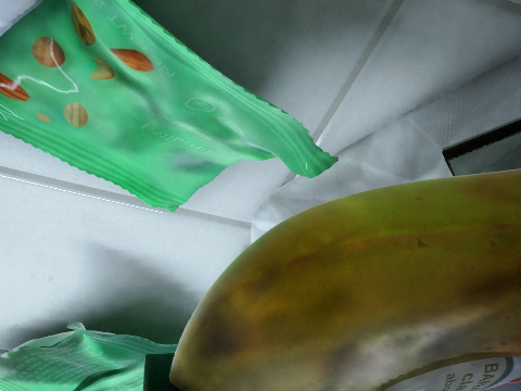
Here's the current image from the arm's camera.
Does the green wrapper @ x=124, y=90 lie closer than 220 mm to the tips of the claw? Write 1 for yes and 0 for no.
1
